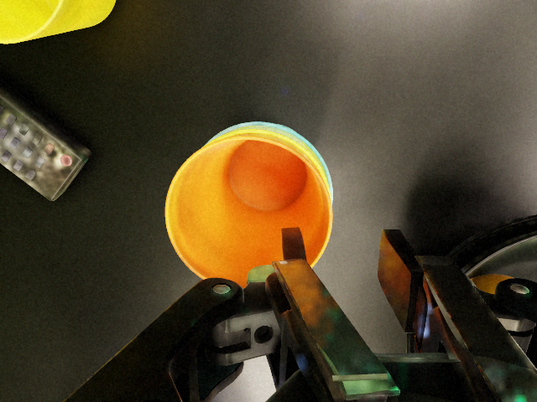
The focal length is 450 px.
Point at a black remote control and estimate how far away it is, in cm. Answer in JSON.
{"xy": [54, 169], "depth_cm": 32.3}
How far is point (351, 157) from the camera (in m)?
0.318
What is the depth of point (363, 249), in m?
0.338
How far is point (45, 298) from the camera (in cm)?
37.7
